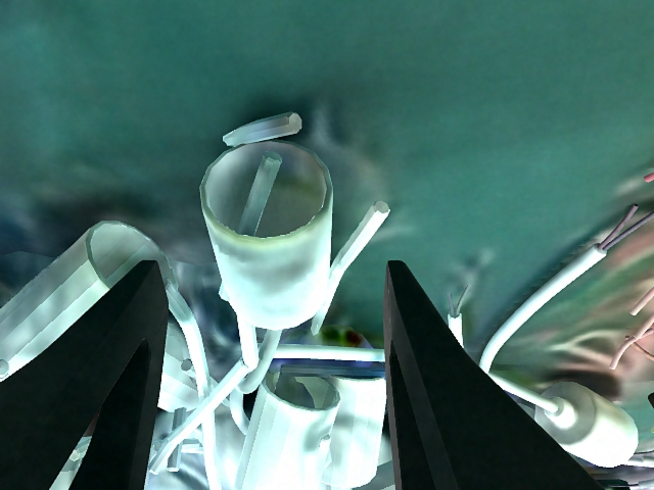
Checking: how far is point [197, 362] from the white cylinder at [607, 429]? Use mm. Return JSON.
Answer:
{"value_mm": 164}
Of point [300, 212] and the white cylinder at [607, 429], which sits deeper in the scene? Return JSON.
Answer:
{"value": "white cylinder at [607, 429]"}
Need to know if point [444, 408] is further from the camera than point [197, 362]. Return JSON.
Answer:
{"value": false}
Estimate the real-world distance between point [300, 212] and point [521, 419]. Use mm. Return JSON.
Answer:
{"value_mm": 87}
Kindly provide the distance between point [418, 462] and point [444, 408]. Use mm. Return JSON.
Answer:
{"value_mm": 34}
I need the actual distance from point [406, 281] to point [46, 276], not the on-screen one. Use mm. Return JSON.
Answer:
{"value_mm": 92}
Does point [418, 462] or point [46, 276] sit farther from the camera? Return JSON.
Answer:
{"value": "point [46, 276]"}
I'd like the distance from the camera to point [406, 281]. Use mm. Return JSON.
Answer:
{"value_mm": 108}
